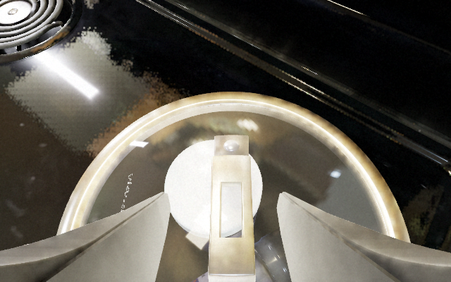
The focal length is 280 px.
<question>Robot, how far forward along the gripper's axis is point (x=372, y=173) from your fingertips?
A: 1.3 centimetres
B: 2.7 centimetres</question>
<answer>B</answer>
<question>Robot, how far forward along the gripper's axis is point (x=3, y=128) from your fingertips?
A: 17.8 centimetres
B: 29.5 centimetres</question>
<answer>A</answer>
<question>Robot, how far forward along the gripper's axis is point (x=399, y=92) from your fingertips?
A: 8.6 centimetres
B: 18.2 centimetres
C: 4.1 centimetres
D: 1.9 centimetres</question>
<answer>B</answer>
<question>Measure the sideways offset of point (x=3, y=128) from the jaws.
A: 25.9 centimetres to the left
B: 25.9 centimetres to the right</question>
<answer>A</answer>
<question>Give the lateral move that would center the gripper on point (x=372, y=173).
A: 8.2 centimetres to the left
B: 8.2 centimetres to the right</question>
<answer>B</answer>
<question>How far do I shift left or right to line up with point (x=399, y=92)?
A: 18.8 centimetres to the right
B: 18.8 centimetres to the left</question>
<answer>A</answer>
